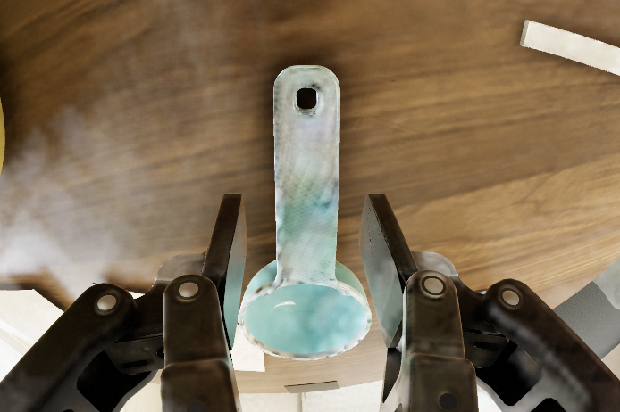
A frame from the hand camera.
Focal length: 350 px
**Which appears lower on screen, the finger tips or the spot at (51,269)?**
the spot at (51,269)

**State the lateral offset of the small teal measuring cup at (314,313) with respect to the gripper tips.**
right: 10 millimeters

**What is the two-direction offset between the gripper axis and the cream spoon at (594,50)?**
right: 116 millimeters and up: 65 millimeters

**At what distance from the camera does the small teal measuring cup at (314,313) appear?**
187 millimeters

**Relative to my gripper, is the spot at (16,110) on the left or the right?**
left

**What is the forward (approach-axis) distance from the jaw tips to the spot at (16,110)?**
23 millimeters

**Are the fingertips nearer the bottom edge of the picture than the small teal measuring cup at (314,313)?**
no

